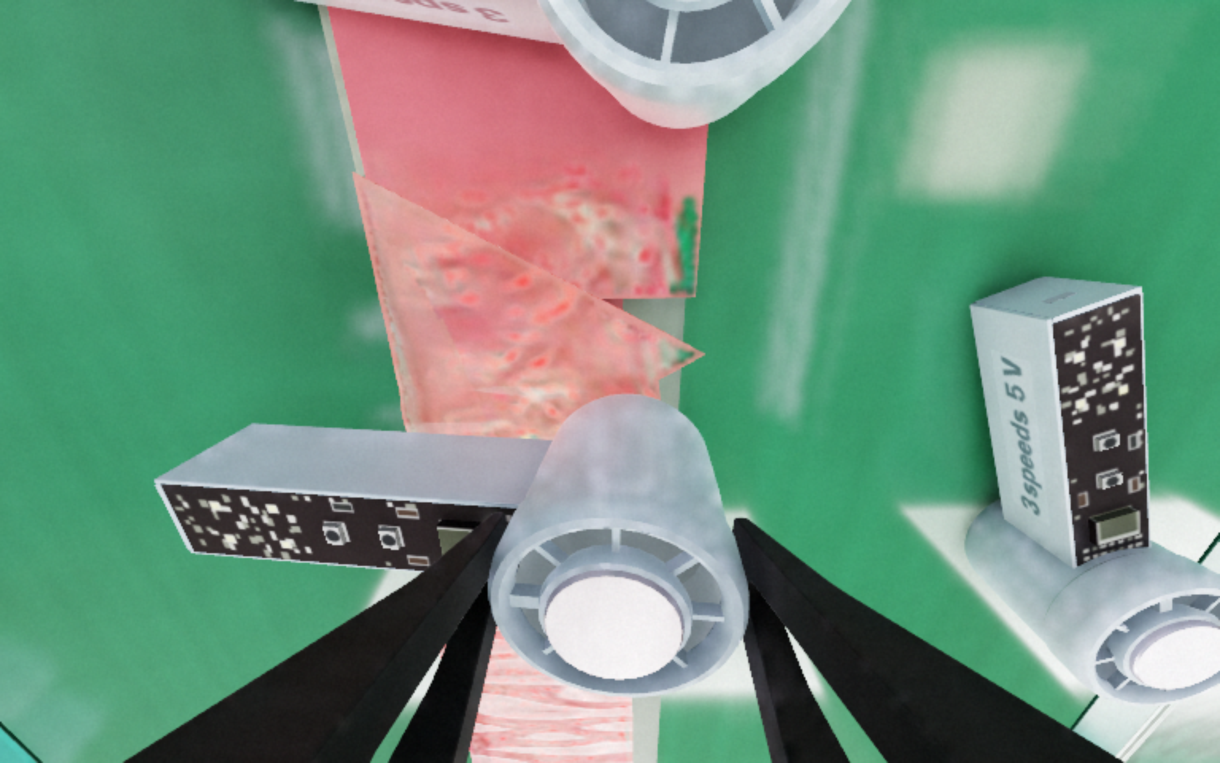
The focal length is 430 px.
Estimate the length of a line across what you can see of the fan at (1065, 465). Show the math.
Real span ~ 15.8 cm
Endpoints: (1017, 286), (1130, 705)
Apparent span = sqrt((1130 - 1017)**2 + (705 - 286)**2) = 434 px
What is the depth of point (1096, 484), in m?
0.146
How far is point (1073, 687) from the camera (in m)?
0.259
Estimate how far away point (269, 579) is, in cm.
21.2
